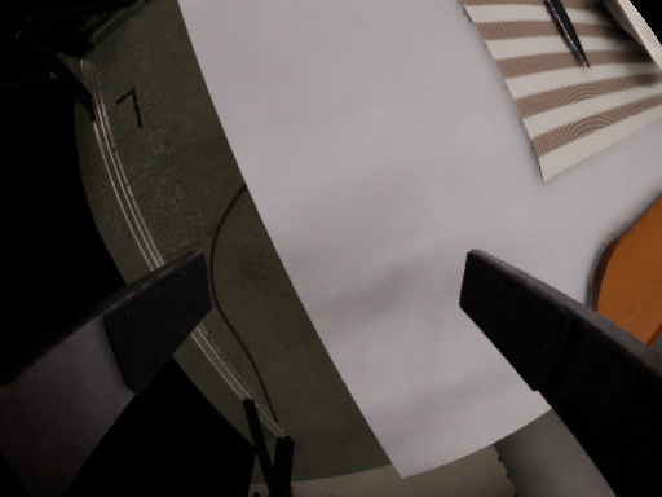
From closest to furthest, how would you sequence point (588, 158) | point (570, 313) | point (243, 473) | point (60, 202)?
point (570, 313), point (588, 158), point (60, 202), point (243, 473)

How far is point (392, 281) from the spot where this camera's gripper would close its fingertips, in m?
0.05

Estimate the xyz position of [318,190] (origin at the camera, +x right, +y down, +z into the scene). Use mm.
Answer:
(-6, -26, 118)

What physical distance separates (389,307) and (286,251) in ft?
0.20

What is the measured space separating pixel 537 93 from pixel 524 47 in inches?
1.14

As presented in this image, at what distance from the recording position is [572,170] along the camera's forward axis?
0.377 ft

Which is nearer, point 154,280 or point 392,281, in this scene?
point 154,280

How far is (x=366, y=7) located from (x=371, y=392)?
0.723ft

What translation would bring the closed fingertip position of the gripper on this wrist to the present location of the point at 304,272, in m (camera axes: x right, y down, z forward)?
(-0.015, 0.000, 0.037)

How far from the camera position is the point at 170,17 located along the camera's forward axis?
0.57m

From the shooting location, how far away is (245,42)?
0.10 meters

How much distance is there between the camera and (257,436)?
2.981 feet

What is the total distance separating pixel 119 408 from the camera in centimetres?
4.0

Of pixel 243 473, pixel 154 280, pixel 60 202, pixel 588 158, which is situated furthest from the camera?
pixel 243 473

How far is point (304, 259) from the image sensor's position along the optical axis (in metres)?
0.13

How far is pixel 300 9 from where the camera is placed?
91 millimetres

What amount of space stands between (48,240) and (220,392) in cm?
96.8

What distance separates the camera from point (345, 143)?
0.11 meters

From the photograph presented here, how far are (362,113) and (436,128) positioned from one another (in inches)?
1.40

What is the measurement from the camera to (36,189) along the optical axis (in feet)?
1.63

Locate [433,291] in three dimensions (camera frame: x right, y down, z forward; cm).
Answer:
(5.5, 2.3, 13.5)

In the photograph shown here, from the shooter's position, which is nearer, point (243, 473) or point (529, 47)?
point (529, 47)

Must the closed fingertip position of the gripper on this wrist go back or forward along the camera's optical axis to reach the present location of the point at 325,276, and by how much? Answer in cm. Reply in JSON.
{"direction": "forward", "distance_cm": 3.8}

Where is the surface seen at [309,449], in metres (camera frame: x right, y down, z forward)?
(-0.119, 1.117, 1.192)

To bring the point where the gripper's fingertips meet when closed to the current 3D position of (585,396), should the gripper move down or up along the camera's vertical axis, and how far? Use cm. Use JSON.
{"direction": "down", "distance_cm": 1.8}

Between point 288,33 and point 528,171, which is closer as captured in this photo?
point 288,33

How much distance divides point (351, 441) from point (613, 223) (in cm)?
148.9
